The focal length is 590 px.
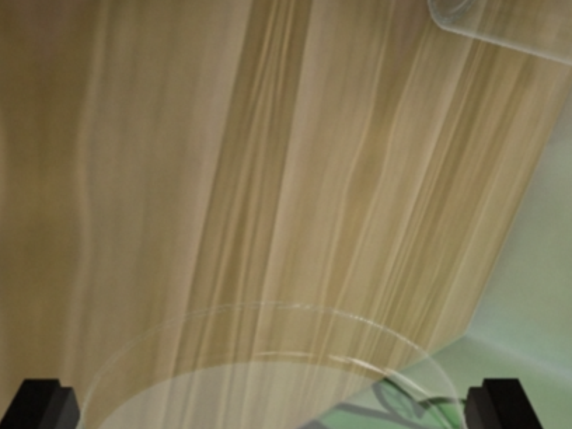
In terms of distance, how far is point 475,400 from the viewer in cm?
10.9

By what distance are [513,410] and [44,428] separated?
84 mm

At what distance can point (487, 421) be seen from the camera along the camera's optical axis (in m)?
0.105

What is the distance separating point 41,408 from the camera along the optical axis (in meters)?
0.106

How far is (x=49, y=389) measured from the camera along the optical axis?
11.0 cm

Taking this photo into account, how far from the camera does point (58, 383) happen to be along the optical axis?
0.113 meters

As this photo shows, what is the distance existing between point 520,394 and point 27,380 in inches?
3.67

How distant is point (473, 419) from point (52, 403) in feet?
0.257

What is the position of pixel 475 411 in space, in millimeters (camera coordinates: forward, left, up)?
(108, -35, -36)

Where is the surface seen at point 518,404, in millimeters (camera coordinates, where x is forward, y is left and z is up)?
(107, -42, -35)

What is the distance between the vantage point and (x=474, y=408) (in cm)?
10.9

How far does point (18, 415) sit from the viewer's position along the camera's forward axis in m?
0.105

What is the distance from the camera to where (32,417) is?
0.105 meters

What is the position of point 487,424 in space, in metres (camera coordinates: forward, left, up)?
(0.104, -0.036, -0.037)

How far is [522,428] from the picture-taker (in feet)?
0.336
